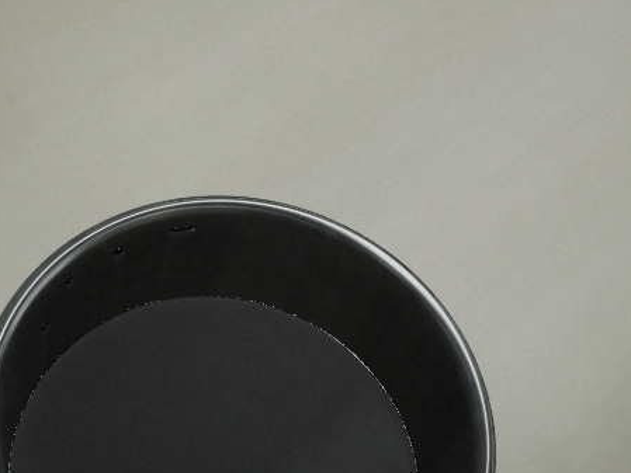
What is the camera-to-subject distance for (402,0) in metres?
0.492

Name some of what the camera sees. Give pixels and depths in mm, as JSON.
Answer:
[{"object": "gray metal cup", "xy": [111, 445], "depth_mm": 246}]

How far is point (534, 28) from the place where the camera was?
1.639ft

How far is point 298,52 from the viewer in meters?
0.467

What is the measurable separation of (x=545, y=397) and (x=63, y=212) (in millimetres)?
164

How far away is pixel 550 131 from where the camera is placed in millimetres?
473

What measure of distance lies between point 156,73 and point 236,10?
44 mm

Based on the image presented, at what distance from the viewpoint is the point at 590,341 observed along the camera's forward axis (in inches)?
16.79

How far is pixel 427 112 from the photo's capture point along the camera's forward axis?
0.465 m

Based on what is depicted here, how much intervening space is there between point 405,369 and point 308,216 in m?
0.037

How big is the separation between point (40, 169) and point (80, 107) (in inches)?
1.14

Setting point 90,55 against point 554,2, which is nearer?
point 90,55

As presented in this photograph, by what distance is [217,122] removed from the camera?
0.442 m

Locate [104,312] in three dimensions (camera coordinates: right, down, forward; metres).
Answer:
(-0.042, 0.015, 0.257)

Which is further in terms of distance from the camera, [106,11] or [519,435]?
[106,11]

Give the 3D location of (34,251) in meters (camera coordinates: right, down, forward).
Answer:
(-0.087, 0.005, 0.400)

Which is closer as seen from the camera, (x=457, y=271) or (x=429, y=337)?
(x=429, y=337)

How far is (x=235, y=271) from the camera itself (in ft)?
0.858
